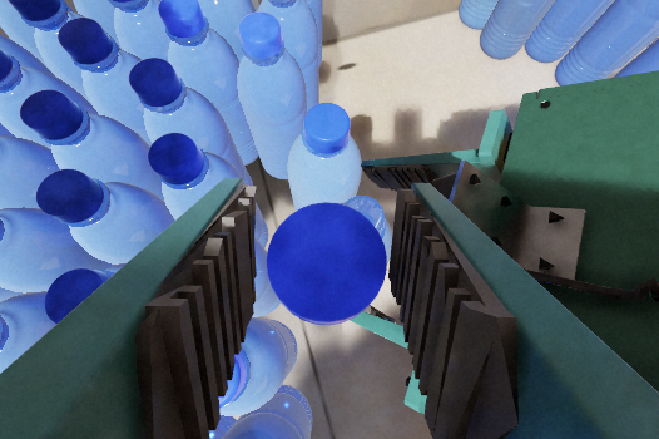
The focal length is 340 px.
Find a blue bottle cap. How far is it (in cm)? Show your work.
Pixel: (336, 238)
Opposite edges: (283, 305), (369, 220)
Apparent size = sqrt((369 - 283)^2 + (305 - 220)^2) = 121 px
True size: about 2.8 cm
Depth = focal length * true size / apparent size = 340 * 2.8 / 121 = 7.9 cm
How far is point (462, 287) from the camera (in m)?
0.04
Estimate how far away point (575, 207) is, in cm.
12.0
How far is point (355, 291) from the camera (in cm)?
7.5
